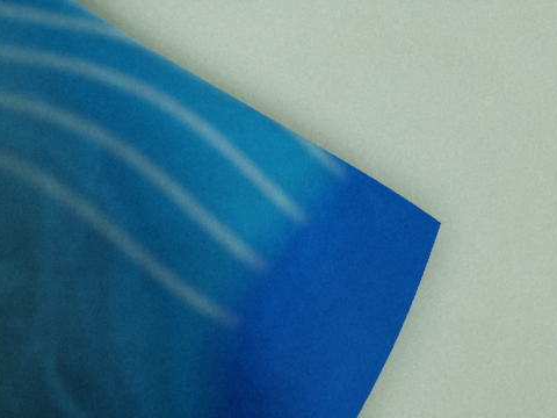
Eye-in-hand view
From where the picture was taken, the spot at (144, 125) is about 78 millimetres away.
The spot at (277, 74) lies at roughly 96 millimetres from the camera.
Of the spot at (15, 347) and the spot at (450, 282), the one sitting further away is the spot at (450, 282).
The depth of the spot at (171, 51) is 92 millimetres.
